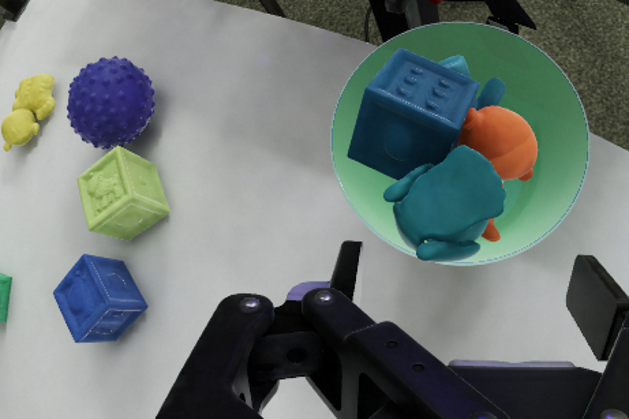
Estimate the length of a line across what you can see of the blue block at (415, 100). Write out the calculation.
True size ~ 7.4 cm
Endpoints: (382, 173), (434, 61)
Size in pixels = sqrt((434 - 382)**2 + (173 - 61)**2) = 123 px
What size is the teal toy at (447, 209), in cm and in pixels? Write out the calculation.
True size ~ 5.7 cm
Endpoints: (400, 235), (501, 182)
Size in pixels = sqrt((501 - 400)**2 + (235 - 182)**2) = 114 px
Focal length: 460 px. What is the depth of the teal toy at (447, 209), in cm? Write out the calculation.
Distance = focal length * true size / size in pixels = 460 * 5.7 / 114 = 23.0 cm
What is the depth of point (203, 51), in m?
0.399
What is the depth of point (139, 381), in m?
0.362
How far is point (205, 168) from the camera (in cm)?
37.7
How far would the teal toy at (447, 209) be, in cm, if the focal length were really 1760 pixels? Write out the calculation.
Distance = focal length * true size / size in pixels = 1760 * 5.7 / 114 = 88.0 cm
